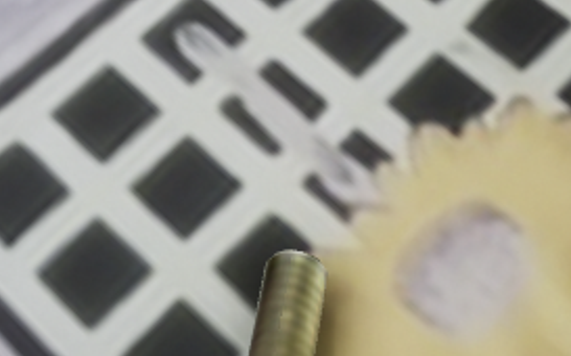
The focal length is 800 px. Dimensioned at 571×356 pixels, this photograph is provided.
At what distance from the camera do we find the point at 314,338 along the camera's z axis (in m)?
0.12

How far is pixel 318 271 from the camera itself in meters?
0.12

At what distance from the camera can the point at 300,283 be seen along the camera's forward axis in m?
0.12

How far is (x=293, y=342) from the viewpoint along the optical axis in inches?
4.46

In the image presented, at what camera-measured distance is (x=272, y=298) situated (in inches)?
4.61

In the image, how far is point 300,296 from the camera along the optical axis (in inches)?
4.59

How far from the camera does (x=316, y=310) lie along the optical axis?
11.8 centimetres

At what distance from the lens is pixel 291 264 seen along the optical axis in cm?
11.9

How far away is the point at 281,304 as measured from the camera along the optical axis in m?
0.12
